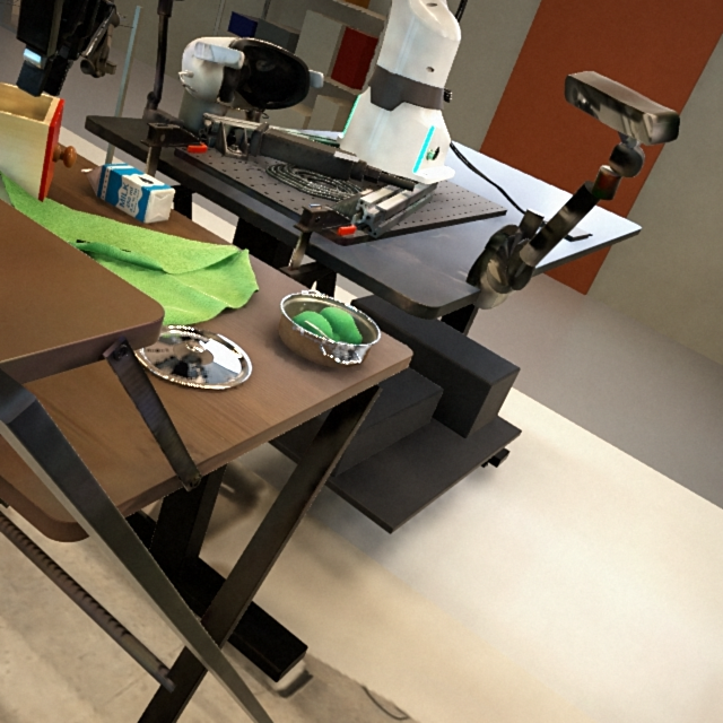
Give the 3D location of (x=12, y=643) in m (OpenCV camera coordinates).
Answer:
(-0.531, 0.429, 1.129)

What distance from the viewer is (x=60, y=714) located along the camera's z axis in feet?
3.475

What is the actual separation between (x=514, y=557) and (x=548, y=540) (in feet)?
0.526

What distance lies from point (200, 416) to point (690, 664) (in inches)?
60.44

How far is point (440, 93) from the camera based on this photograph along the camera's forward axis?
3.725 ft

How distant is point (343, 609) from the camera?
4.699 ft

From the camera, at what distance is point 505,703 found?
136.8 centimetres

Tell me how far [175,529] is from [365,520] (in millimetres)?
549

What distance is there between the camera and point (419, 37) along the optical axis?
107.4 centimetres

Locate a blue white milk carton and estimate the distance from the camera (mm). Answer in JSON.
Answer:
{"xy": [149, 194], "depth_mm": 820}

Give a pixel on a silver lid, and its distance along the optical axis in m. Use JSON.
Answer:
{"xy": [208, 357], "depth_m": 0.617}

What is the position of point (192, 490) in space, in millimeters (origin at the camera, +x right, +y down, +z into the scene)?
(-278, 213, 1221)

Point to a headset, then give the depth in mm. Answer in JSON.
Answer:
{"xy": [282, 72], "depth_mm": 1175}

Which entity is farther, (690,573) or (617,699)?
(690,573)

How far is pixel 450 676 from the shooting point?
1378 millimetres

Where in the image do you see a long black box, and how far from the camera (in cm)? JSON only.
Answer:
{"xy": [334, 159], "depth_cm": 105.3}

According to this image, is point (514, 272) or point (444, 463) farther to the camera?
point (444, 463)

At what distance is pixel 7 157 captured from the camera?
0.710 metres

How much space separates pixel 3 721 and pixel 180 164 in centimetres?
80.2

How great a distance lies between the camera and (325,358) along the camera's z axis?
0.673 meters

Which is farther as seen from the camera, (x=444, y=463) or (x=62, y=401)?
(x=444, y=463)
